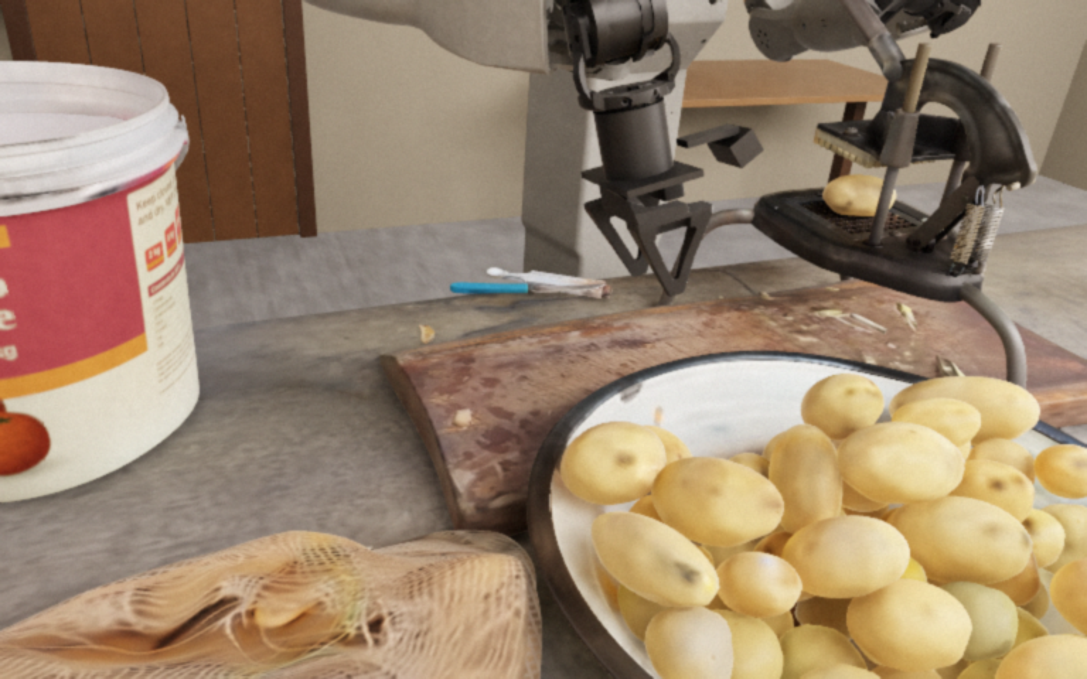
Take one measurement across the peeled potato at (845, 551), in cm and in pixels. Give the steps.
Actual size ≈ 5.1 cm
Opposite edges: (828, 517), (866, 593)
Size in the image = sqrt((866 - 828)^2 + (593 - 517)^2) = 85 px
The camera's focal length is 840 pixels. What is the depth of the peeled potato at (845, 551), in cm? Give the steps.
Distance = focal length * actual size / size in the image = 840 * 5.1 / 85 = 50.4 cm
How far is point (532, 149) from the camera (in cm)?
130.5
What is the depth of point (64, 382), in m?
0.653
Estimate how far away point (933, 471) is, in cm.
54.4
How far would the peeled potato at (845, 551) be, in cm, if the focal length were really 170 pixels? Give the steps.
Distance = focal length * actual size / size in the image = 170 * 5.1 / 85 = 10.2 cm
